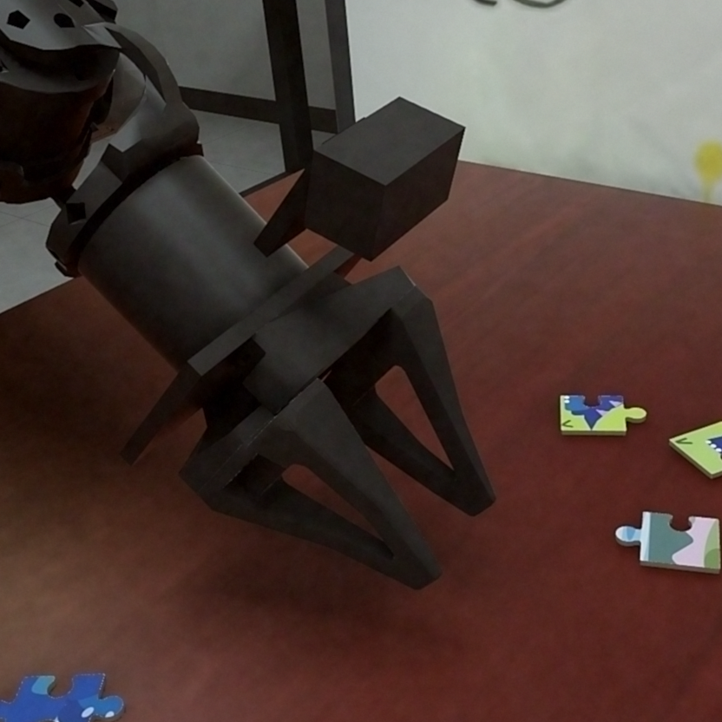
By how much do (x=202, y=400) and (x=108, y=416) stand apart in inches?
7.42

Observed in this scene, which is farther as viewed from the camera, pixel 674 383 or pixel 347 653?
pixel 674 383

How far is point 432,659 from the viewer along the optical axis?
0.348 m

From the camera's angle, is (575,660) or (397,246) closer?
(575,660)

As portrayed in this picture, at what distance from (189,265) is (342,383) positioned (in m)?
0.079

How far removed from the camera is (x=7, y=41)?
0.305 metres

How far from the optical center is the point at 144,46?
0.317 metres

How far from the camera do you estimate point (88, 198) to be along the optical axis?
31.0 cm

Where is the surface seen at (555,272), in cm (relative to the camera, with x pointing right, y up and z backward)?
(11.9, 5.4, -60.4)

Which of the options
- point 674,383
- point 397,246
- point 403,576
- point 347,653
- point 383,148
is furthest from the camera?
point 397,246

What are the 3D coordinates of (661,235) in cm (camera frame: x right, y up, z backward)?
(19.4, 8.1, -63.8)

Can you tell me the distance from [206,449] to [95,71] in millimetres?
127

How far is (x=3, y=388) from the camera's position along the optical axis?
0.542 meters

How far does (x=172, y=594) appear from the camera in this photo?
0.389 meters

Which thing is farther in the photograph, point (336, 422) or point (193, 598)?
point (193, 598)

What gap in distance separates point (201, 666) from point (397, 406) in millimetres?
178

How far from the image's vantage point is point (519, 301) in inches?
22.68

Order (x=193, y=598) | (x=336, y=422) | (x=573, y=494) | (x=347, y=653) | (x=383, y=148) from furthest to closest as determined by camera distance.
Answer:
(x=573, y=494), (x=193, y=598), (x=347, y=653), (x=336, y=422), (x=383, y=148)

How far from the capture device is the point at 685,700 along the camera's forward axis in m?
0.322

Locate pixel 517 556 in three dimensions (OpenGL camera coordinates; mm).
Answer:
(62, -77, -389)

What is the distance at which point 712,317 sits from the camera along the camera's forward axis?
540 mm

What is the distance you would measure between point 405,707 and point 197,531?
0.131 m

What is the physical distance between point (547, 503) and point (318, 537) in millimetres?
127
